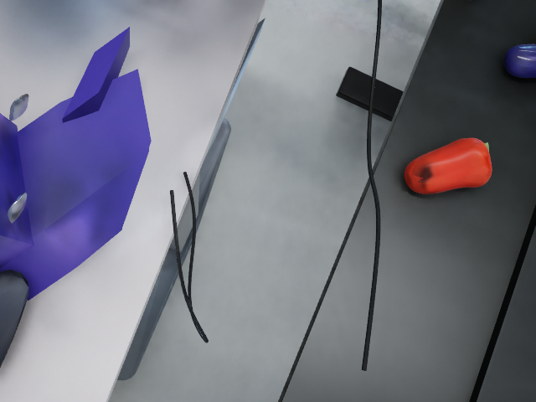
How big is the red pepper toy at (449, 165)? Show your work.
Physical size ≈ 7.5 cm
Edges: (404, 172), (490, 159)
Size in the image = √((490 − 404)² + (172 − 159)²) = 87 px
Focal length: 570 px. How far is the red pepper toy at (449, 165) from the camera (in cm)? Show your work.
Distance from the camera = focal length × physical size / size in the image = 570 × 7.5 / 87 = 49.1 cm
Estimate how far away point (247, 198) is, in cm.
125.2
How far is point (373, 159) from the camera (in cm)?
130.0
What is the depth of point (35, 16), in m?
0.415
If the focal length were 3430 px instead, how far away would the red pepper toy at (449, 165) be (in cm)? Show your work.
Distance from the camera = focal length × physical size / size in the image = 3430 × 7.5 / 87 = 295.7 cm
